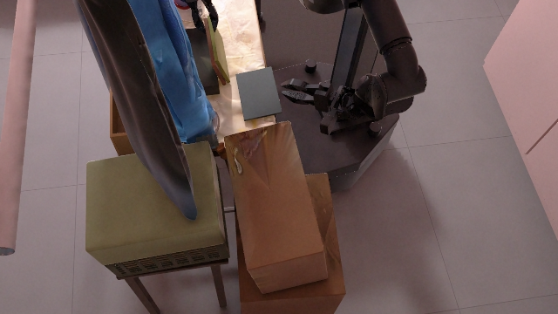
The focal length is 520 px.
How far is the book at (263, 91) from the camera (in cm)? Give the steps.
True span ≈ 13.0 cm
Edges: (239, 97), (277, 89)
Span in pixels = √((277 − 239)² + (97 − 89)²) = 39 px
Depth = focal length × true span / span in pixels = 520 × 13.0 / 39 = 173.3 cm
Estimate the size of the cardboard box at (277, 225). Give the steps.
True span ≈ 48.6 cm
Edges: (253, 128), (292, 286)
Span in pixels = √((292 − 253)² + (286 − 128)²) = 163 px
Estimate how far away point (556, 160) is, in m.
2.307
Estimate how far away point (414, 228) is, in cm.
239.4
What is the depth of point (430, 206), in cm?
245.1
